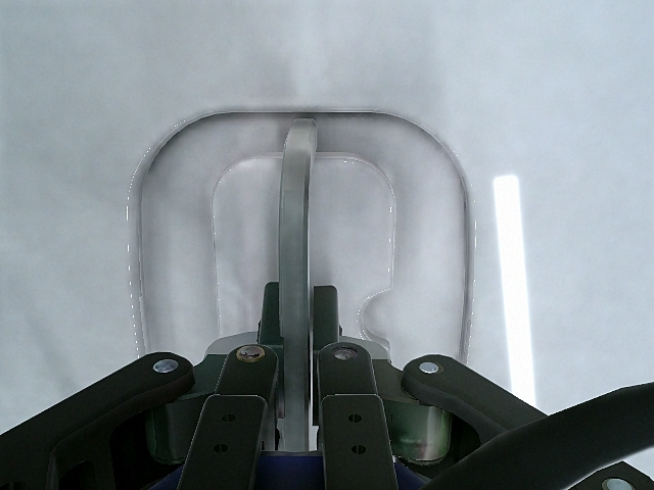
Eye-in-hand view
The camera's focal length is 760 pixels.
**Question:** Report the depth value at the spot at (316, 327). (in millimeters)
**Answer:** Around 188 mm.

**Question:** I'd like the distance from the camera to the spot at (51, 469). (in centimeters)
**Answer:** The spot at (51, 469) sits about 13.5 cm away.

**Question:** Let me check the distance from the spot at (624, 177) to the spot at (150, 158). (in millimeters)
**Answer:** My estimate is 127 mm.

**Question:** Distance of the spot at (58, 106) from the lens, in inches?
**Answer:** 7.8 in from the camera.

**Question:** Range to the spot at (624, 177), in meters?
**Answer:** The spot at (624, 177) sits about 0.203 m away.

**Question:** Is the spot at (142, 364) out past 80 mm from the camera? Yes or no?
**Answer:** Yes.

